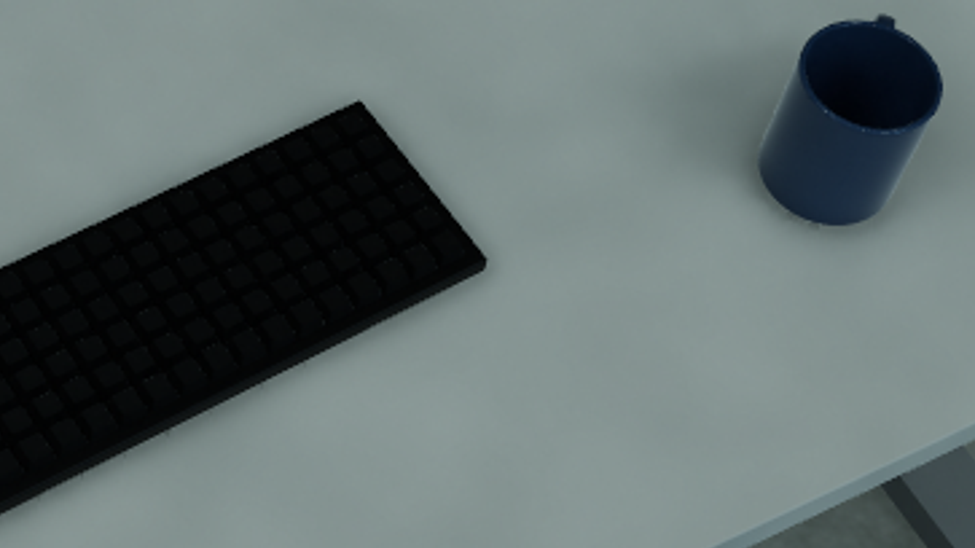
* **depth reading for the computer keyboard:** 1.39 m
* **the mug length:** 0.12 m
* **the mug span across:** 0.08 m
